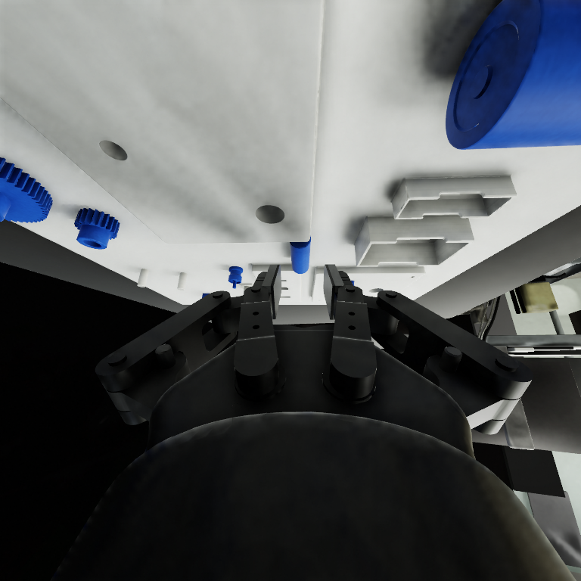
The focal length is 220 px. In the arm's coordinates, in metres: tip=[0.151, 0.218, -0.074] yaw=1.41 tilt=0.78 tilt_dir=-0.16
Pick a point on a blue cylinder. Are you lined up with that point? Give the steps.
Blue cylinder: at (298, 265)
Where the gripper would land, going straight down: (302, 248)
Offset right in the image ≈ -0.003 m
Offset up in the image ≈ -0.030 m
Image right, in the arm's axes = (cos(yaw), sin(yaw)) = (cos(1.41), sin(1.41)) = (0.160, 0.987)
Image up, in the arm's axes = (-sin(yaw), cos(yaw)) = (-0.987, 0.160)
Move = offset right × image right + offset up × image up = -0.003 × (0.160, 0.987) + (-0.030) × (-0.987, 0.160) = (0.029, -0.008) m
New position = tip + move = (0.151, 0.218) + (0.029, -0.008) = (0.180, 0.210) m
Length of the move = √(0.029² + (-0.008)²) = 0.030 m
Lined up (within 0.02 m)? 0.030 ≥ 0.02, so no
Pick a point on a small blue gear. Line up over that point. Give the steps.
Small blue gear: at (100, 223)
Where the gripper would land, going straight down: (302, 248)
Offset right in the image ≈ -0.135 m
Offset up in the image ≈ 0.022 m
Image right, in the arm's axes = (cos(yaw), sin(yaw)) = (cos(1.41), sin(1.41)) = (0.160, 0.987)
Image up, in the arm's axes = (-sin(yaw), cos(yaw)) = (-0.987, 0.160)
Move = offset right × image right + offset up × image up = -0.135 × (0.160, 0.987) + 0.022 × (-0.987, 0.160) = (-0.043, -0.130) m
New position = tip + move = (0.151, 0.218) + (-0.043, -0.130) = (0.108, 0.088) m
Length of the move = √((-0.043)² + (-0.130)²) = 0.137 m
Lined up to begin with (within 0.02 m)? 0.137 ≥ 0.02, so no
